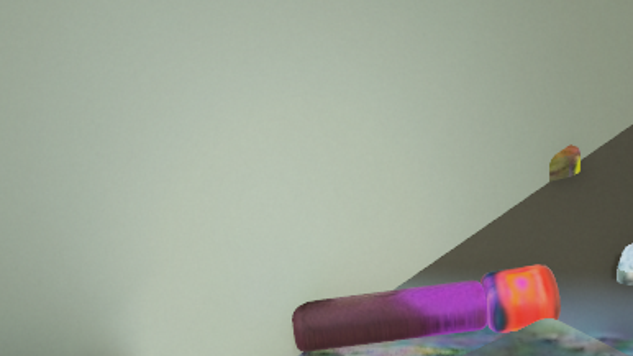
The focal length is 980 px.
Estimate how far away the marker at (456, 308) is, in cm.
31.7
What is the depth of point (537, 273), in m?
0.322
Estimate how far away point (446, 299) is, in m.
0.322
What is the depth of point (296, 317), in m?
0.325
